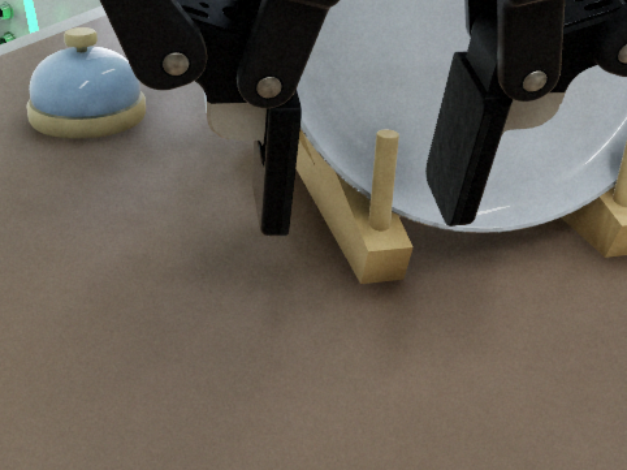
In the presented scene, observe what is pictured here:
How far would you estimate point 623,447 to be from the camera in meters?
0.241

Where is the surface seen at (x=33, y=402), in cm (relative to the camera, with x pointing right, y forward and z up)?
(-8.8, 24.1, -5.2)

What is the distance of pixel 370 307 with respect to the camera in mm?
293

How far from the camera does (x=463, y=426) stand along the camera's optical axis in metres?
0.244

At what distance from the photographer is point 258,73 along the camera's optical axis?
0.148 metres

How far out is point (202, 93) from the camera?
0.479 meters

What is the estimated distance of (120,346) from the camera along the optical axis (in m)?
0.266

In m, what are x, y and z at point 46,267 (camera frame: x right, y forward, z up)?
(-0.107, 0.305, -0.013)

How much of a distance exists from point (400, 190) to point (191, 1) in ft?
0.590

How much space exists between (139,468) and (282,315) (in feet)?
0.273

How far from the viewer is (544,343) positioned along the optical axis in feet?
0.922

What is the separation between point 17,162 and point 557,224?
0.261 meters

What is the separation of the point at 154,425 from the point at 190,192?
15.1 centimetres

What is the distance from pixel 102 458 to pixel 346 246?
5.27 inches

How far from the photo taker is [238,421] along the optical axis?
240mm

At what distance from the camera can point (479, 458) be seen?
9.18 inches

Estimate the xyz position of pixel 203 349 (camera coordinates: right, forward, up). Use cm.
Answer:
(-3.8, 26.7, -3.9)

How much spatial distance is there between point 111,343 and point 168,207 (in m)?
0.097
